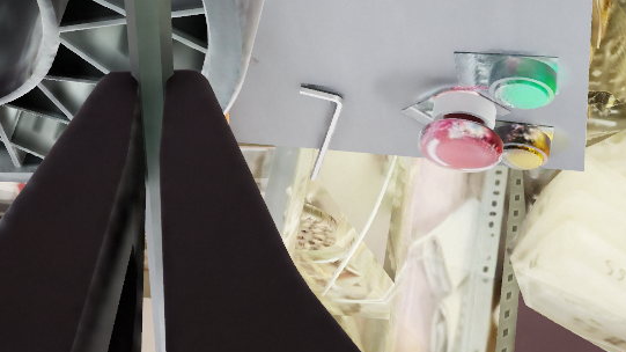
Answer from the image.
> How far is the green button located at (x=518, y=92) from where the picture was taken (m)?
0.455 meters.
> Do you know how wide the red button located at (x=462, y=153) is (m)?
0.039 meters.
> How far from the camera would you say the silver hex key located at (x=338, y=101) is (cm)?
51.6 centimeters.
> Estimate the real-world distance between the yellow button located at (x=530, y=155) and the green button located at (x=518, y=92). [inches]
2.4 inches.
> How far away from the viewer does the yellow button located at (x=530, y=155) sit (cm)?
50.1 centimeters.
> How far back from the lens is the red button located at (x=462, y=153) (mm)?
481 millimeters.
